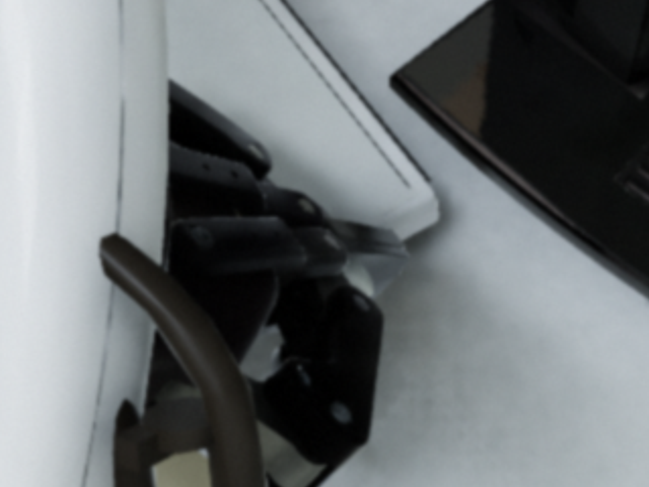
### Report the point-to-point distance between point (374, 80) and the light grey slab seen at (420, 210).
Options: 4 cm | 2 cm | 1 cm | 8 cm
8 cm

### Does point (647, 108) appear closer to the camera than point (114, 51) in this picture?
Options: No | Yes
No

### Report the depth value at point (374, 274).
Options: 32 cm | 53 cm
32 cm

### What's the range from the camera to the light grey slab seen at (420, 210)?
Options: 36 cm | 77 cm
36 cm

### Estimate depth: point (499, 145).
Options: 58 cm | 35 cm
35 cm

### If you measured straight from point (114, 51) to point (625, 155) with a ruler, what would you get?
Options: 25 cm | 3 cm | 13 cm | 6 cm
25 cm

